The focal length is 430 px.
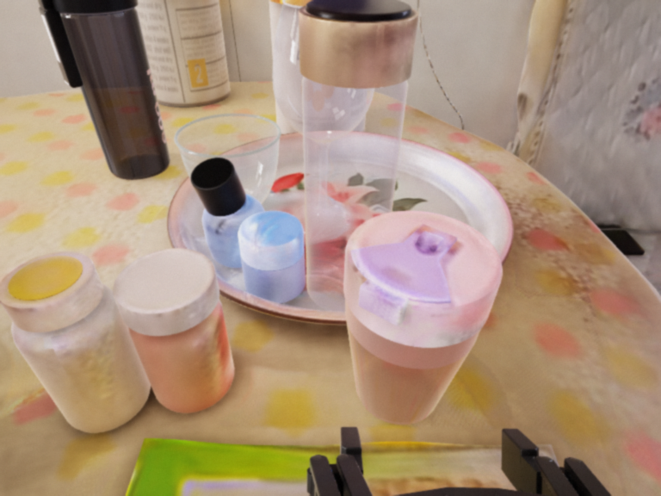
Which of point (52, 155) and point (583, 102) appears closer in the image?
point (52, 155)

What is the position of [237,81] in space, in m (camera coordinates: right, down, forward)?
(-0.172, -0.307, 0.787)

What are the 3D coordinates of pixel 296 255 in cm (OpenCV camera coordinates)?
(-2.5, 0.5, 31.9)

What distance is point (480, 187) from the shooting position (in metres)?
0.438

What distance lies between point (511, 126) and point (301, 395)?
2.715 feet

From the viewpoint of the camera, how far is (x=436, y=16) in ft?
2.487

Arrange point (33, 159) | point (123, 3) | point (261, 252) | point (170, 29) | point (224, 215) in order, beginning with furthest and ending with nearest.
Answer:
point (170, 29), point (33, 159), point (123, 3), point (224, 215), point (261, 252)

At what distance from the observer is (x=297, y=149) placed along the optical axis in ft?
1.726

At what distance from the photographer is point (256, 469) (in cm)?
23.1

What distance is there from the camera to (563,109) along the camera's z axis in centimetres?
76.5

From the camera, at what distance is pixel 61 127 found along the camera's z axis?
1.993 ft

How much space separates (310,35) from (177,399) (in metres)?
0.217

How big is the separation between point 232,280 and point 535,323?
9.62 inches

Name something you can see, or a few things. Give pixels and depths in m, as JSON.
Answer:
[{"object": "pink lidded cup", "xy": [409, 387], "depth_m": 0.224}, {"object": "black bottle", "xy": [107, 72], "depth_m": 0.414}]

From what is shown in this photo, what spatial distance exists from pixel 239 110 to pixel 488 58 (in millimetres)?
489

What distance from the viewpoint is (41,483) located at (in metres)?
0.233

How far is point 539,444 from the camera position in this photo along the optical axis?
0.824ft

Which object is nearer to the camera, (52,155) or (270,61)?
(52,155)
